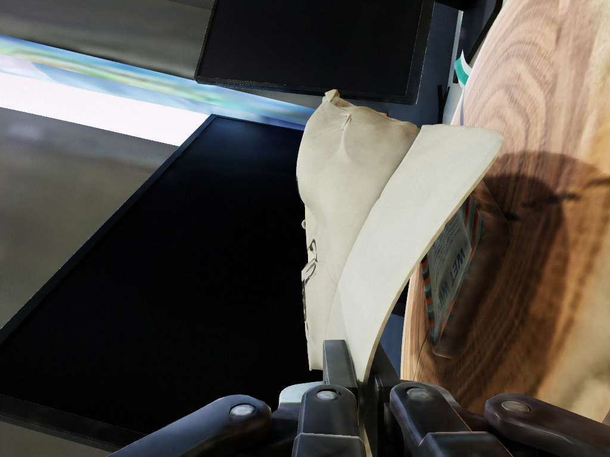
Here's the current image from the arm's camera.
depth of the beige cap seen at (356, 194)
approx. 0.180 m

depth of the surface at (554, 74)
approx. 0.183 m

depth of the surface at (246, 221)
approx. 0.542 m

